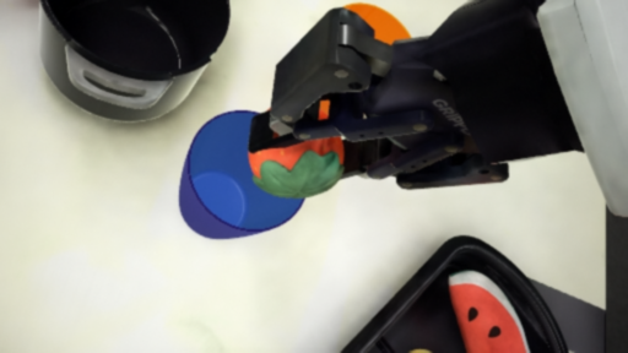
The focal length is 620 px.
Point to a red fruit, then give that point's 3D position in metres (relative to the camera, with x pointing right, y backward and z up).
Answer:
(301, 168), at (-0.007, -0.317, 0.004)

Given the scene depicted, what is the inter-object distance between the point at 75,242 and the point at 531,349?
36.9cm

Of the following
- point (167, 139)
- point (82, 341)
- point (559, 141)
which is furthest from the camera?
point (167, 139)

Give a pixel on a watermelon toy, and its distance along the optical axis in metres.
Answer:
[470, 294], 0.466 metres

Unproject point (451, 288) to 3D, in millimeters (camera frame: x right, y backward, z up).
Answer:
(105, -473, -85)

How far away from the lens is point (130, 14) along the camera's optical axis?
1.517 feet

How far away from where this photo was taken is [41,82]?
0.421 metres

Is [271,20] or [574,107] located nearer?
[574,107]

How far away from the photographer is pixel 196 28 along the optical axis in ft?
1.480

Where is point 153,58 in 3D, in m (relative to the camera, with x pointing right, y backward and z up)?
(-0.117, -0.457, 0.087)

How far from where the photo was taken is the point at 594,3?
152 millimetres

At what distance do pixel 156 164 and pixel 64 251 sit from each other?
8.5 cm

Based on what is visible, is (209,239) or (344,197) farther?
(344,197)

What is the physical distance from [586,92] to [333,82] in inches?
4.33

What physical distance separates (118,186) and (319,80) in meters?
0.224

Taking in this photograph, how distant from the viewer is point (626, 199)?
6.57 inches

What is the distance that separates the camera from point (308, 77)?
0.818 feet

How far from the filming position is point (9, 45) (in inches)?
16.51

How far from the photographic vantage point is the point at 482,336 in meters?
0.458
